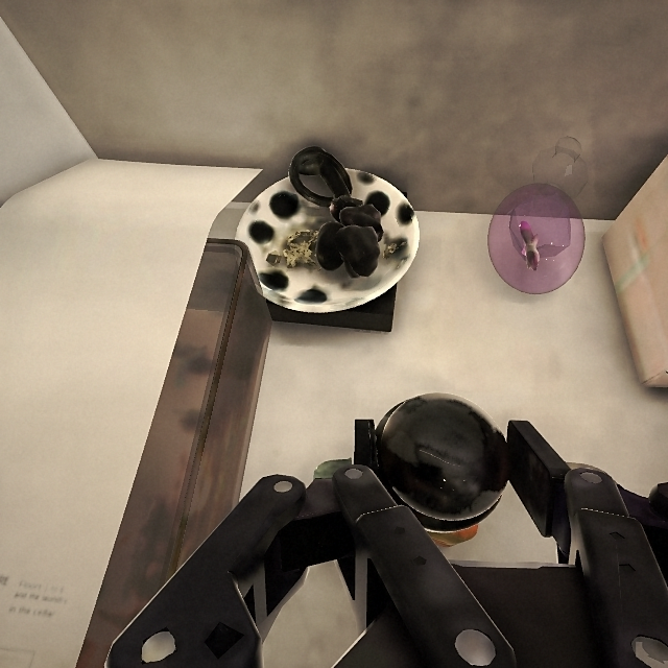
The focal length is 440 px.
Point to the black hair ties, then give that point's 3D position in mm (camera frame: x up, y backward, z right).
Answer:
[359,219], at (57, -221, 13)

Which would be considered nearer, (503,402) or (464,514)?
(464,514)

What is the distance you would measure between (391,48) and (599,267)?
16.9cm

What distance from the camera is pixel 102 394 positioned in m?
0.163

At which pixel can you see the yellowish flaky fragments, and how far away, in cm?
(297, 256), 24.5 cm

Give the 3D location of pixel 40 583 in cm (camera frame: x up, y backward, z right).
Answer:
(-7.7, -13.7, -9.1)

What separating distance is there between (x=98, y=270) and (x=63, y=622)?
0.418 feet

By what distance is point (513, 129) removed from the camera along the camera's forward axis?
22.6cm

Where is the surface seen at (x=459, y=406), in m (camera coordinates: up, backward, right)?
(-0.024, -0.146, 0.042)

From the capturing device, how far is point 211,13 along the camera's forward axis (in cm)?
19.4

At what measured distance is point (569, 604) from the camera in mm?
80

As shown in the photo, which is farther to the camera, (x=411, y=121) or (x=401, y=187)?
(x=401, y=187)

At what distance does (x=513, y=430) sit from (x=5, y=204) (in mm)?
247

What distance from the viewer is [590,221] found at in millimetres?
274

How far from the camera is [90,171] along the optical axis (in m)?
0.249

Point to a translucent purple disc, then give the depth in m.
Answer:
(553, 232), 0.225 m

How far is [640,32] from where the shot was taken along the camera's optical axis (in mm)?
179

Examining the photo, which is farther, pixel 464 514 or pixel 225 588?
pixel 464 514

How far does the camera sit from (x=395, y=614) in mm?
79
